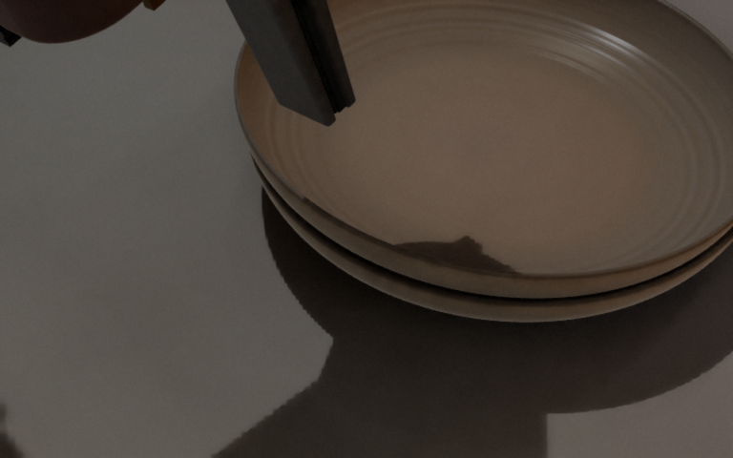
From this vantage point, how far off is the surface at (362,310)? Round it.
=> 47 cm, roughly.
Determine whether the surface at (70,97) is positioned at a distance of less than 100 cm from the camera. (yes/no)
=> yes
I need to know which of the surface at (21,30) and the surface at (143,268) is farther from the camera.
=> That's the surface at (143,268).
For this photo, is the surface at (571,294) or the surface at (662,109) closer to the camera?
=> the surface at (571,294)
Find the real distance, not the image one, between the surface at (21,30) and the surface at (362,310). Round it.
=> Looks like 19 cm.
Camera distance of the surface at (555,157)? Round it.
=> 51 cm from the camera.
